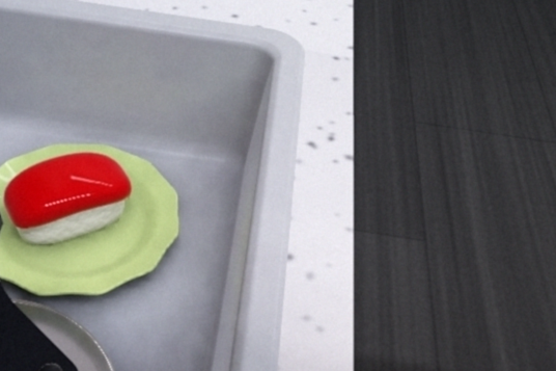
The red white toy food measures 4 centimeters across.
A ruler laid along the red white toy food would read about 5 centimeters.
